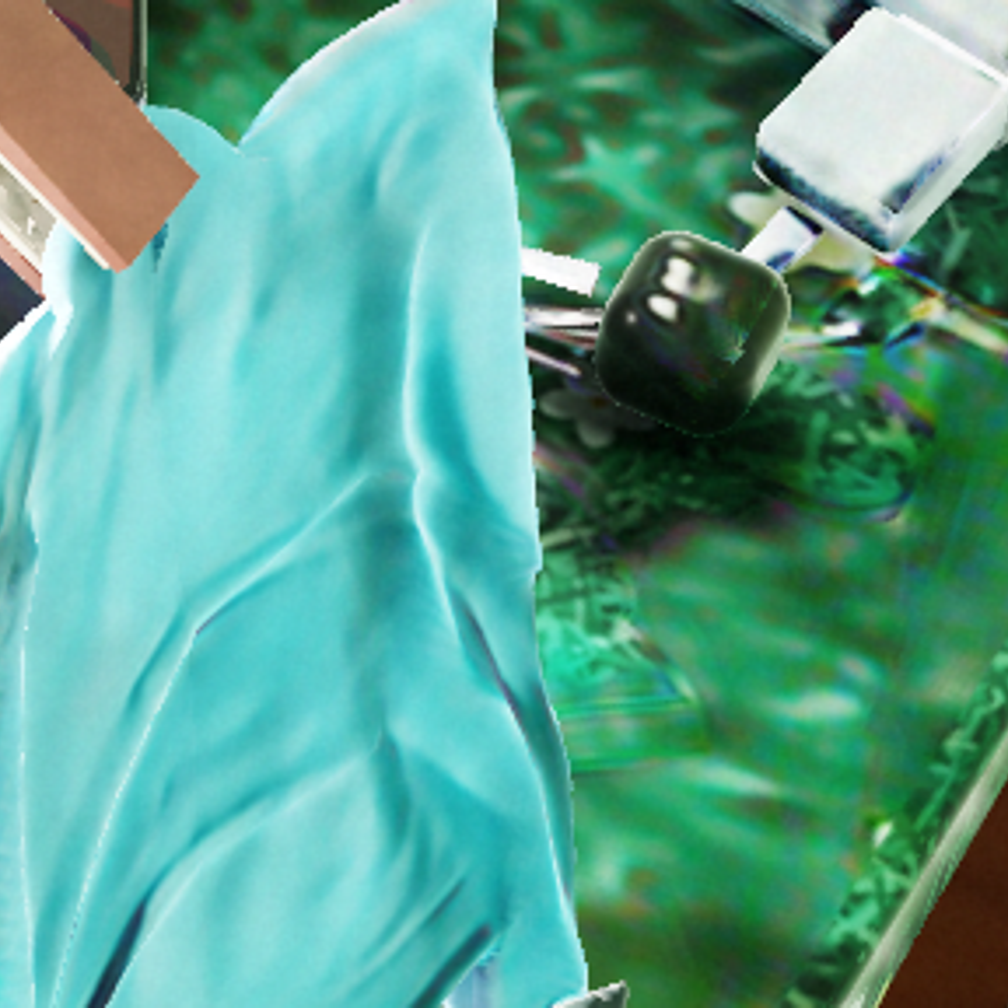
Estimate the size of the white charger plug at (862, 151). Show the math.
True span ≈ 5.5 cm
Endpoints: (812, 209), (950, 52)
Span in the image = √((950 − 812)² + (209 − 52)²) = 209 px
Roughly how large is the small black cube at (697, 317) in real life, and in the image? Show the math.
True span ≈ 4.5 cm
Endpoints: (655, 419), (726, 248)
Span in the image = √((726 − 655)² + (419 − 248)²) = 185 px
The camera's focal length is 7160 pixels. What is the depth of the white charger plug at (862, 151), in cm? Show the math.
Depth = focal length × true span ÷ span in the image = 7160 × 5.5 ÷ 209 = 188.4 cm
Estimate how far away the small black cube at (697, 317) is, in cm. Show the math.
Depth = focal length × true span ÷ span in the image = 7160 × 4.5 ÷ 185 = 174.2 cm
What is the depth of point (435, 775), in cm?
128.9
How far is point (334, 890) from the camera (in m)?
1.270
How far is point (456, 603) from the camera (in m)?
1.277
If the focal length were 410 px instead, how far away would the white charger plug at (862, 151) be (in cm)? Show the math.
Depth = focal length × true span ÷ span in the image = 410 × 5.5 ÷ 209 = 10.8 cm
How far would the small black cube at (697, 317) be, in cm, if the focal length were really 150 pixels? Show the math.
Depth = focal length × true span ÷ span in the image = 150 × 4.5 ÷ 185 = 3.6 cm
